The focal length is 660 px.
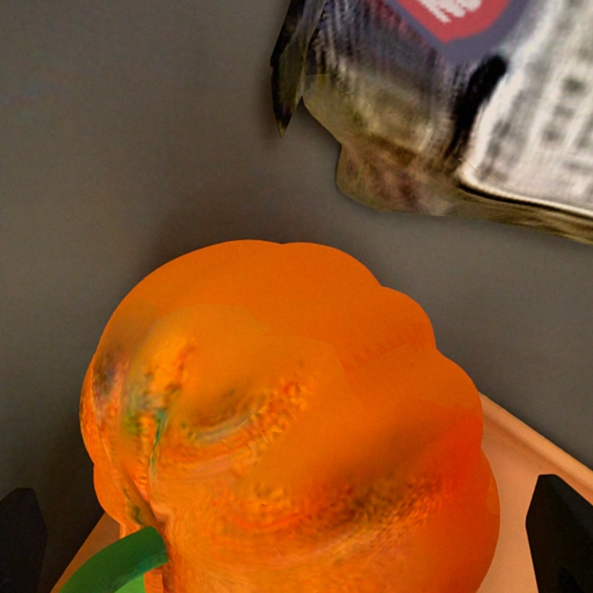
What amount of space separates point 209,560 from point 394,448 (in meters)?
0.031

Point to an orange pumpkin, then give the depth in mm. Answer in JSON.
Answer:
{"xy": [258, 348], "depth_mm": 93}

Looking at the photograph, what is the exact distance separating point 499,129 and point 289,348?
2.51 inches

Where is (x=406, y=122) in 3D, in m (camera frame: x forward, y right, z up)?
(0.135, 0.023, 0.036)

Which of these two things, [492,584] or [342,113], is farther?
[492,584]

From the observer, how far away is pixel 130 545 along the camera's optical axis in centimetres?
11.0

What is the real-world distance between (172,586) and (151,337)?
46 mm

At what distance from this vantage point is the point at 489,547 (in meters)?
0.104

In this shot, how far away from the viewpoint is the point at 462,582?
98 millimetres

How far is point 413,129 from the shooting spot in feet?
0.444

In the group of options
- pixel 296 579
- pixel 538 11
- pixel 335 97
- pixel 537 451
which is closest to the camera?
pixel 296 579

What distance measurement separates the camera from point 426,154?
138 millimetres

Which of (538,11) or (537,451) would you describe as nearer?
(538,11)

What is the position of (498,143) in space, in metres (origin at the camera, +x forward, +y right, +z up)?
(0.126, 0.039, 0.029)

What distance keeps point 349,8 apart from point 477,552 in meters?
0.105

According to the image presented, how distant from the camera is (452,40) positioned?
12.4 centimetres

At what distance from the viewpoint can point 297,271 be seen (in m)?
0.107

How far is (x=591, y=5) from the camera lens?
111mm
